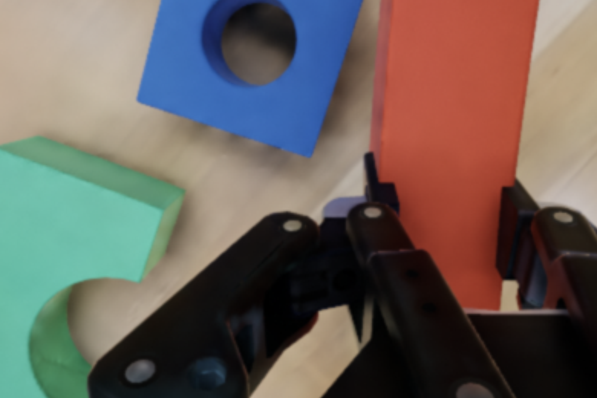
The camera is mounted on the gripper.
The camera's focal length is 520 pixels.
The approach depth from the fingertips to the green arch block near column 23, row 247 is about 3.9 centimeters.
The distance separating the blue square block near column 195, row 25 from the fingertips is 11.2 centimeters.
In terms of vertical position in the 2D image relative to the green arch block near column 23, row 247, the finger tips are further up.
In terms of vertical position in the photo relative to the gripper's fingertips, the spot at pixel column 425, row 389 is further down.
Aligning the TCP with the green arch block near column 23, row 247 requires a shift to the left.
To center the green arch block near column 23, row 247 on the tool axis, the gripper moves 16.5 centimeters left and 5.3 centimeters down.
